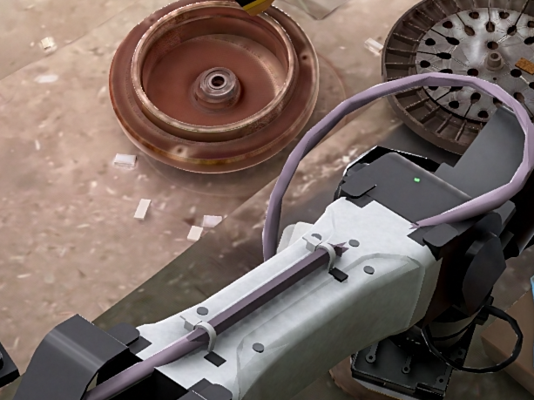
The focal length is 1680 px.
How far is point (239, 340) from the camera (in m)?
0.738
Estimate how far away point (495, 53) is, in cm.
138.9
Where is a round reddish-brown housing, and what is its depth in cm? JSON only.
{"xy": [219, 102], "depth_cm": 144.9}
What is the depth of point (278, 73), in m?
1.471
